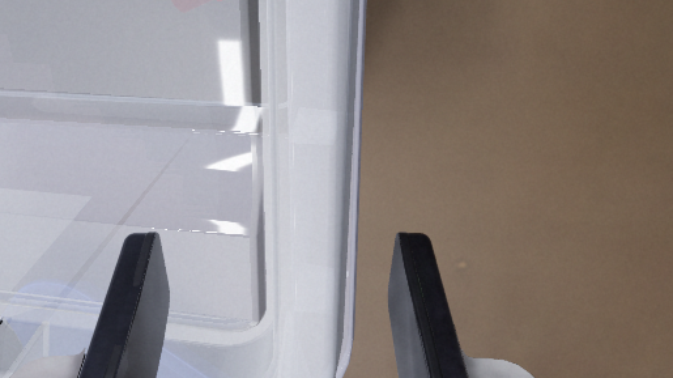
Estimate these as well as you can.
How far does point 367,202 sit to either side of the jaws?
46 mm right
How far does point 593,219 sit to either side of the jaws?
164 mm right
How much further along its pointing direction must the tool tip go to reach the level of point 367,202?
~156 mm
Project the fingertip-to-point 593,219 vector onto the approach axis: how long is it?
~137 mm
